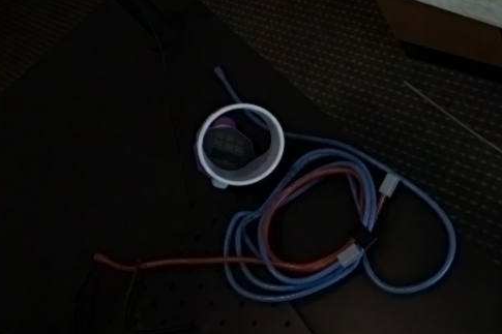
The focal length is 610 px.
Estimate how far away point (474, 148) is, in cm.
135.0
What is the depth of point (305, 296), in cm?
58.5
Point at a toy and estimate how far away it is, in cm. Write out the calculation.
Pixel: (238, 157)
Opposite edges: (194, 153), (283, 135)
Size in pixels = sqrt((283 - 194)**2 + (153 - 135)**2) = 91 px
Actual size ~ 10.3 cm
Depth = focal length * actual size / size in pixels = 610 * 10.3 / 91 = 69.0 cm
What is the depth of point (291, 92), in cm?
73.2
